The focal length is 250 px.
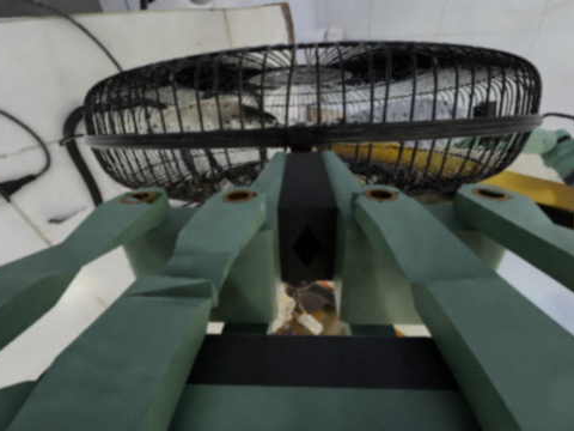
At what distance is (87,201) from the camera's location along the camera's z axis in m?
0.412

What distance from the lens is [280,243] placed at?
6.0cm

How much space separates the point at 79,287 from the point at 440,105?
0.604m

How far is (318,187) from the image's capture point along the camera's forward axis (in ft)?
0.217

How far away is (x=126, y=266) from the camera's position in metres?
0.498

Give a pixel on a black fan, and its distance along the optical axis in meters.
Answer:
(401,177), 0.277 meters

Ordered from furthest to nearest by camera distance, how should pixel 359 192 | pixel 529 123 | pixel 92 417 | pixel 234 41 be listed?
pixel 234 41 → pixel 529 123 → pixel 359 192 → pixel 92 417

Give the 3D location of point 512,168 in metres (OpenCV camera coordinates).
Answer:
(1.086, -0.227, 1.198)

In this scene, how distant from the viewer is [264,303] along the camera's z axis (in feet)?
0.174

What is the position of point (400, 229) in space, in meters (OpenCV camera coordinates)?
(0.016, 0.002, 0.036)

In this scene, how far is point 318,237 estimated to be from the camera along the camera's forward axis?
0.194 ft

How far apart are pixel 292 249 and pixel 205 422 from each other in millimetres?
43

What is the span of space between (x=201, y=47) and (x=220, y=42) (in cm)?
4.1

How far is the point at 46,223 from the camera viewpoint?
1.265ft

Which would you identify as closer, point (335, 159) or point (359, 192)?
point (359, 192)

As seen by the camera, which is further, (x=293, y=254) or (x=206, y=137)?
(x=206, y=137)

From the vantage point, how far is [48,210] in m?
0.382

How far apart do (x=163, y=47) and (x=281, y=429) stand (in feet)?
1.695

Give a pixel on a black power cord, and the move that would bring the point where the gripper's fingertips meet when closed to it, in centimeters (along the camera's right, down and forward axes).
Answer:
(10,186), offset (-36.4, -2.3, 22.7)
